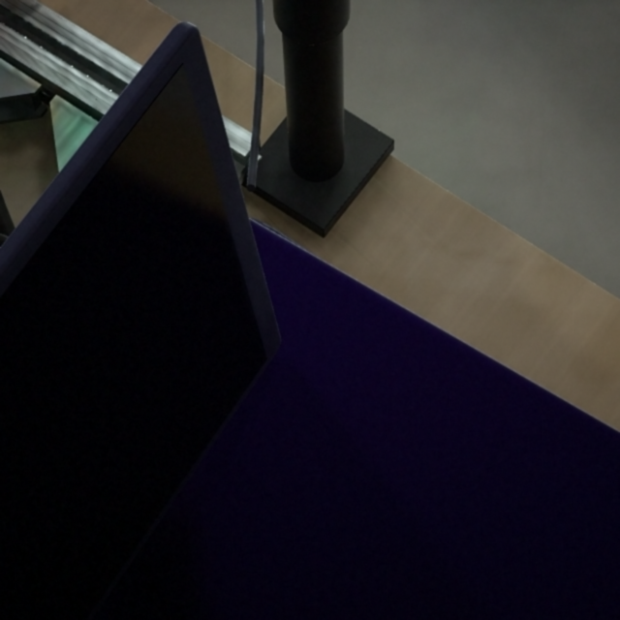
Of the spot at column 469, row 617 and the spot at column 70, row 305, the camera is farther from the spot at column 469, row 617.
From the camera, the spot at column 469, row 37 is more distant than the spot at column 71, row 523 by 143cm.
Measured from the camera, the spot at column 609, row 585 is 97cm away.
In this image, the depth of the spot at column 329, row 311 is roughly 102cm.
